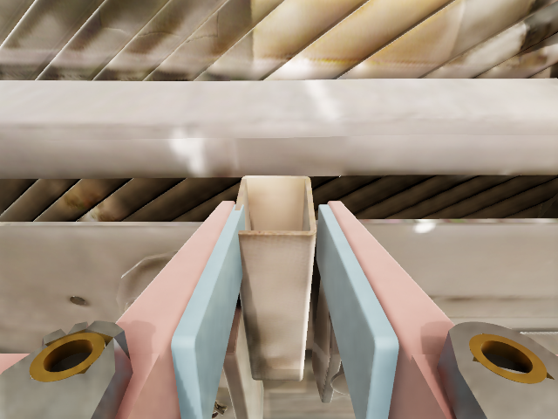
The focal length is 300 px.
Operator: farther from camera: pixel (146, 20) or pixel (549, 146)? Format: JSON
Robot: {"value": "pixel (146, 20)"}
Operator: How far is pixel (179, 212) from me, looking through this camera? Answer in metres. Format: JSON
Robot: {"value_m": 0.211}
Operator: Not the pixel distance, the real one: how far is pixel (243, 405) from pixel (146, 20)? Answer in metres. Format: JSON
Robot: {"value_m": 0.174}
